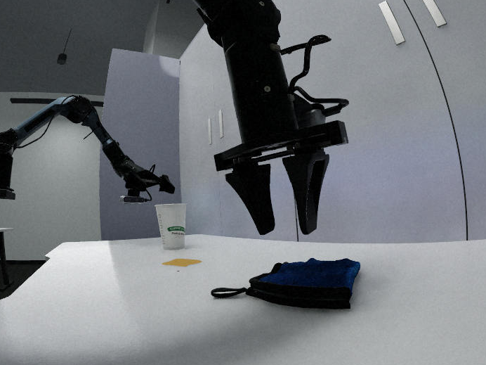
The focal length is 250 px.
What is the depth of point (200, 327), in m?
0.164
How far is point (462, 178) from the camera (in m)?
0.302
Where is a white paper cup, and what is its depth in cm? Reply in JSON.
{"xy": [173, 224], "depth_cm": 60.4}
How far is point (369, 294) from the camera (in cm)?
18.9
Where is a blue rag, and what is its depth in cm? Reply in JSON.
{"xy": [333, 279], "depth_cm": 20.4}
